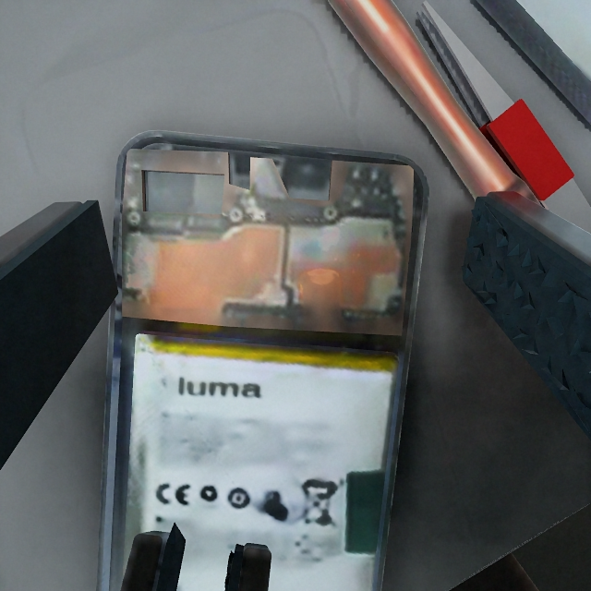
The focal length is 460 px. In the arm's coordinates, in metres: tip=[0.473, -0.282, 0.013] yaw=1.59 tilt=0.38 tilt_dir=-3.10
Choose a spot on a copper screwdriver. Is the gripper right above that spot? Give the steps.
Copper screwdriver: at (410, 67)
Going straight down, the gripper lands at: (287, 243)
Error right in the picture ≈ 0.028 m
Error up in the picture ≈ 0.038 m
Picture right, in the arm's axes = (cos(yaw), sin(yaw)) = (cos(1.59), sin(1.59)) = (-0.019, 1.000)
Picture up, in the arm's axes = (-sin(yaw), cos(yaw)) = (-1.000, -0.019)
Move = error right · picture right + error up · picture up = 0.028 · (-0.019, 1.000) + 0.038 · (-1.000, -0.019) = (-0.039, 0.027) m
Target = tip + move = (0.473, -0.282) + (-0.039, 0.027) = (0.434, -0.255) m
Distance to move = √((-0.039)² + 0.027²) = 0.047 m
Lined up (within 0.02 m)? 0.047 ≥ 0.02, so no
